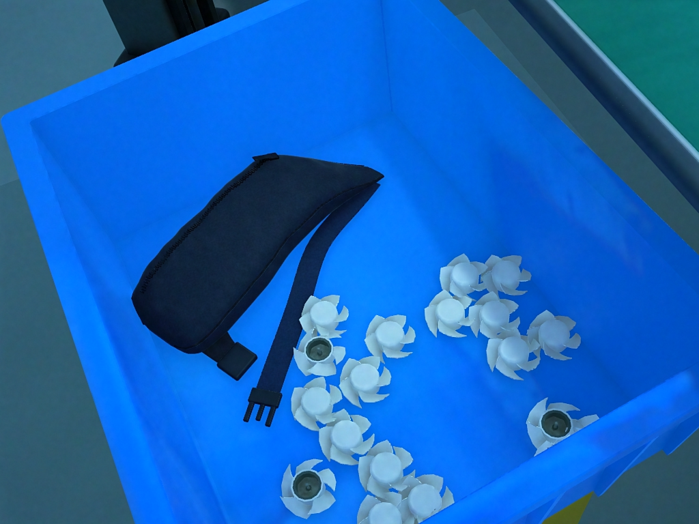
(1) Looking at this photo, what's the depth of the black waist bag at x=175, y=282? Answer in a sentence.
Solution: The black waist bag at x=175, y=282 sits 64.3 centimetres from the camera.
(2) Depth of the fan blade at x=312, y=488 from the viewer? Answer in a sentence.
Solution: In camera coordinates, the fan blade at x=312, y=488 has a depth of 57.3 centimetres.
(3) Tell me the distance between the black waist bag at x=175, y=282 and the fan blade at x=312, y=488. Answer in a sentence.
Solution: The direct distance between the black waist bag at x=175, y=282 and the fan blade at x=312, y=488 works out to 21.0 centimetres.
(4) Estimate how far from the lens the spot at x=250, y=450 is. Answer in a sentence.
Solution: From the viewpoint of this photo, the spot at x=250, y=450 is 60.5 centimetres away.
(5) How far back from the lens is the spot at x=471, y=342? Tell me briefly.
Solution: The scene depth at the spot at x=471, y=342 is 63.4 centimetres.
(6) Depth to the spot at x=181, y=417, please. Answer in a sentence.
Solution: The z-distance from the camera to the spot at x=181, y=417 is 61.2 centimetres.
(7) Distance of the spot at x=207, y=246 from the lens? Tell me briefly.
Solution: The spot at x=207, y=246 is at a depth of 65.5 centimetres.
